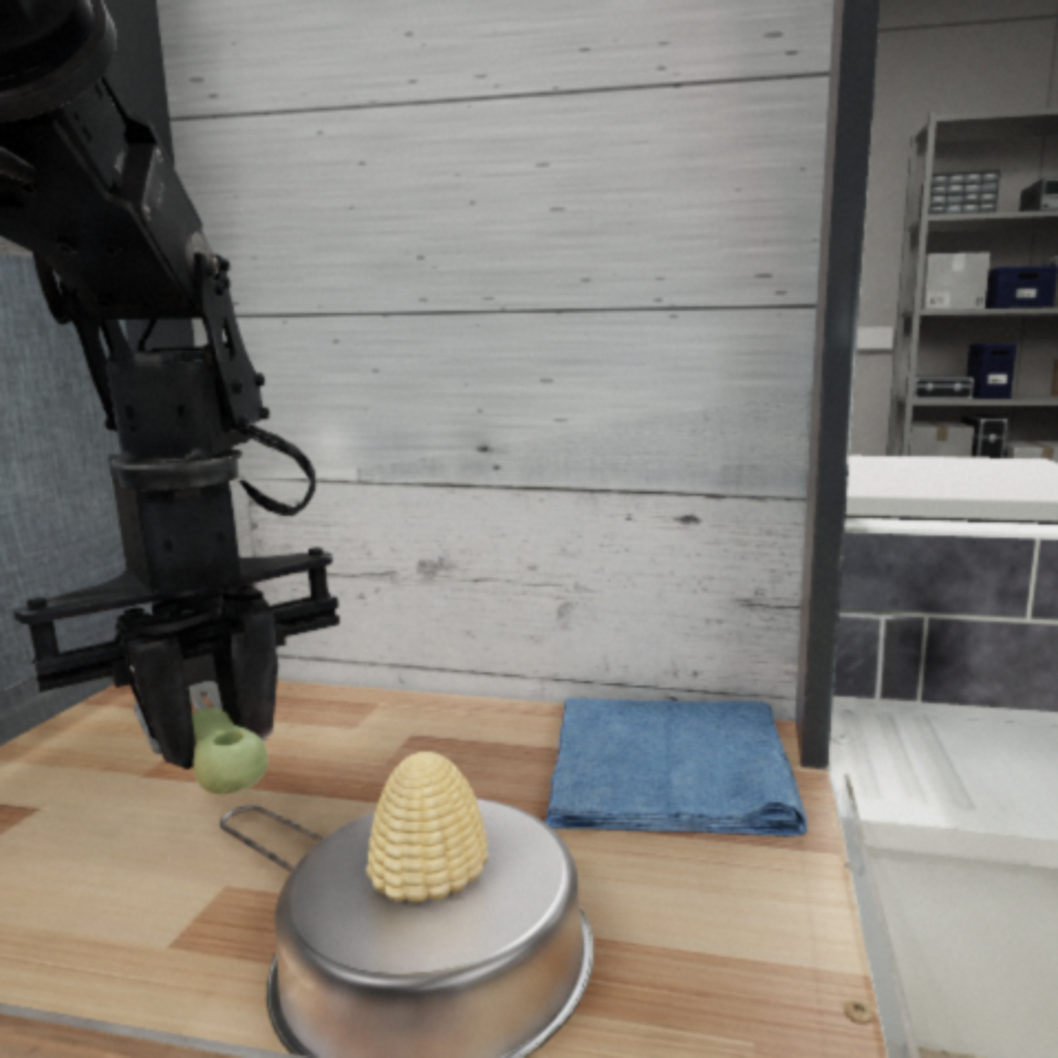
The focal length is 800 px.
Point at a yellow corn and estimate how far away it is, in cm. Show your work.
Pixel: (419, 812)
Opposite edges: (427, 752), (427, 897)
Apparent size = 897 - 752 = 145 px
True size ≈ 4.1 cm
Distance from the camera = focal length * true size / apparent size = 800 * 4.1 / 145 = 22.6 cm
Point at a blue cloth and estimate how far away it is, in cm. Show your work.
Pixel: (605, 768)
Opposite edges: (557, 761), (793, 770)
Apparent size = sqrt((793 - 557)^2 + (770 - 761)^2) = 236 px
True size ≈ 10.3 cm
Distance from the camera = focal length * true size / apparent size = 800 * 10.3 / 236 = 34.9 cm
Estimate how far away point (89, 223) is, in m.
0.216
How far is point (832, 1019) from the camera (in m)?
0.229
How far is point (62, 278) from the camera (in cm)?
23.8
